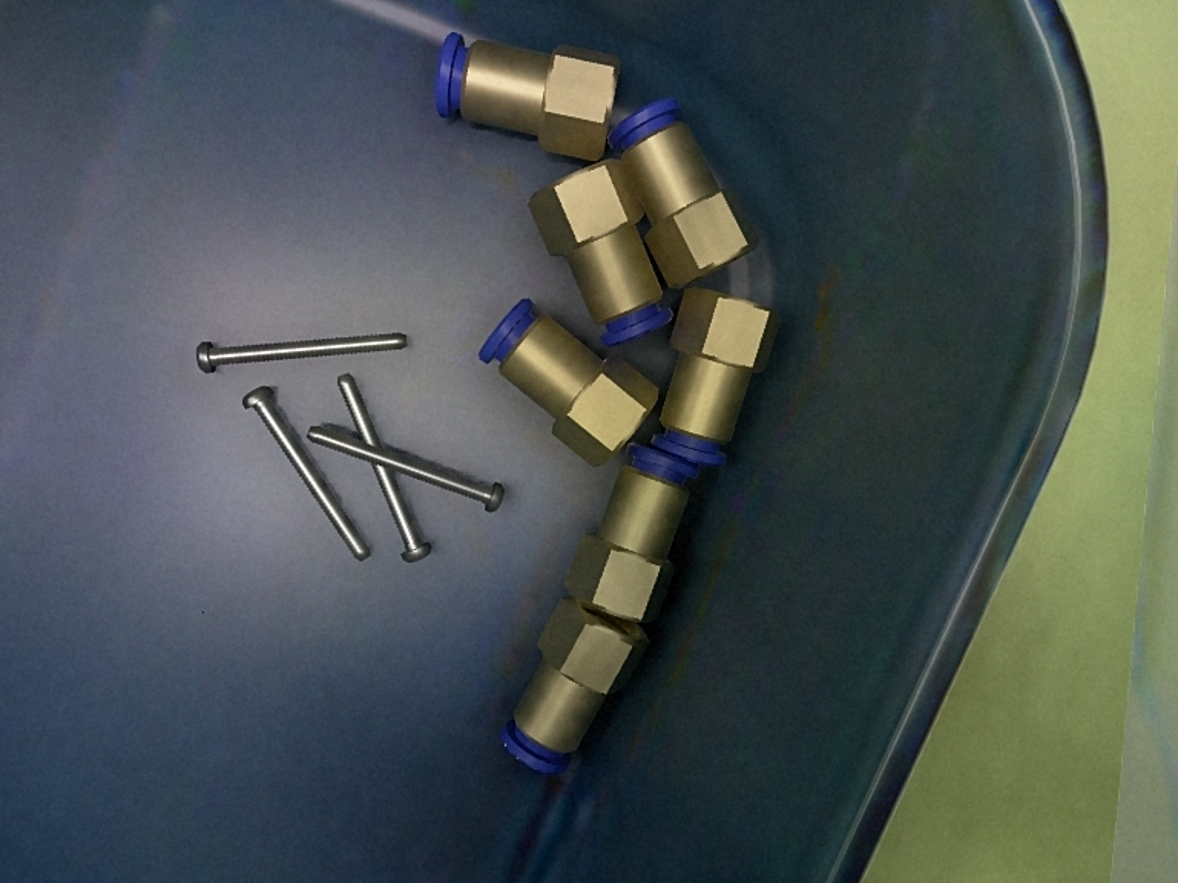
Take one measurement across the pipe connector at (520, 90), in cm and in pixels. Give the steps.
Real span ≈ 2.7 cm
Opposite edges: (437, 73), (611, 109)
Apparent span = √((611 − 437)² + (109 − 73)²) = 178 px
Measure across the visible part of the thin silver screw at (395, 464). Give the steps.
Real span ≈ 3.3 cm
Opposite edges: (306, 435), (502, 500)
Apparent span = √((502 − 306)² + (500 − 435)²) = 206 px
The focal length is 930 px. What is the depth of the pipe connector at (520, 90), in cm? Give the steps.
Distance from the camera = focal length × real span ÷ apparent span = 930 × 2.7 ÷ 178 = 14.1 cm
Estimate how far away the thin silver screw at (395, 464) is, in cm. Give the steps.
Distance from the camera = focal length × real span ÷ apparent span = 930 × 3.3 ÷ 206 = 14.9 cm
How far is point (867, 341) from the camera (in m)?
0.133
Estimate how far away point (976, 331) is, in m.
0.109
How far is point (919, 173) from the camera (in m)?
0.118
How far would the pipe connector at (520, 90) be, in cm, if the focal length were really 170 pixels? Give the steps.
Distance from the camera = focal length × real span ÷ apparent span = 170 × 2.7 ÷ 178 = 2.6 cm
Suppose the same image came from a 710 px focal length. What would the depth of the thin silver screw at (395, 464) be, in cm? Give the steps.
Distance from the camera = focal length × real span ÷ apparent span = 710 × 3.3 ÷ 206 = 11.4 cm
